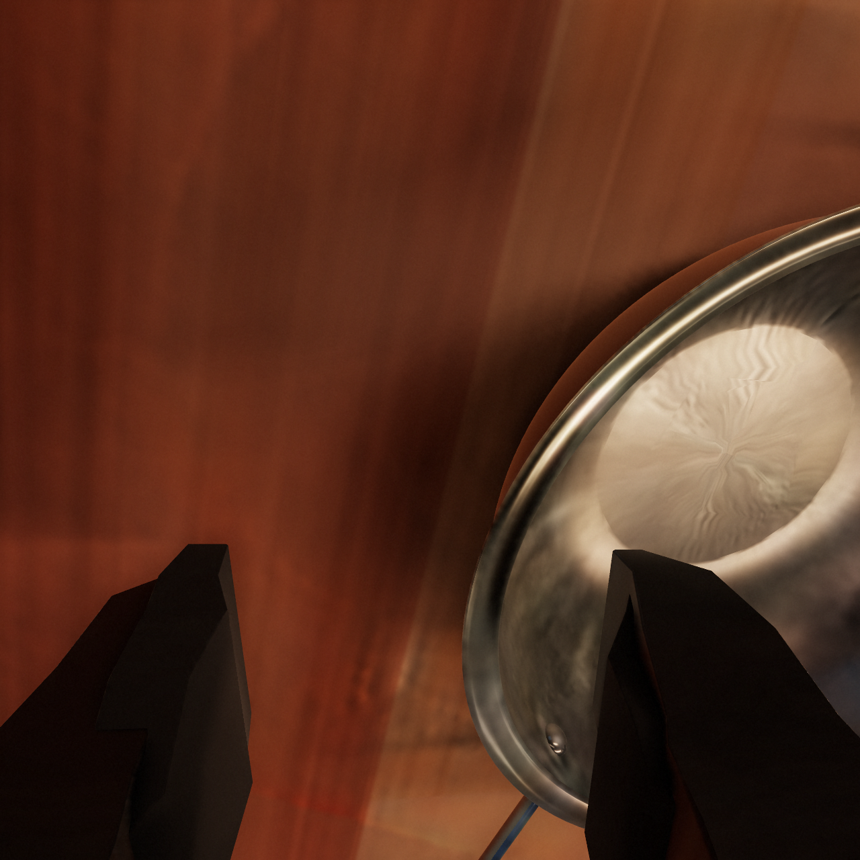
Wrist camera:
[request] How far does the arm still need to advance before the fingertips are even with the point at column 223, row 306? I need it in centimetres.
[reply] Approx. 2.1 centimetres.
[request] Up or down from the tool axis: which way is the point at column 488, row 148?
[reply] Up.
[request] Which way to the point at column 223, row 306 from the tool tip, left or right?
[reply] Left.
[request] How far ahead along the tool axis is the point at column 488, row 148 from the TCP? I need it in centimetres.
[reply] Approx. 2.9 centimetres.
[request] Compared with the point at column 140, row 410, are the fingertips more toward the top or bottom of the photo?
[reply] Bottom.
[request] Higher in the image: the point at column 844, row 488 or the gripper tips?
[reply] The point at column 844, row 488.
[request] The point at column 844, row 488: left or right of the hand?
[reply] Right.
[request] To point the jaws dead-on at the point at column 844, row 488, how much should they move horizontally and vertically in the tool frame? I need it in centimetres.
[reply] Right: 6.5 centimetres, down: 1.2 centimetres.
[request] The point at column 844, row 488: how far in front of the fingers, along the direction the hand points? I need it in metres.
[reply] Approx. 0.042 metres.
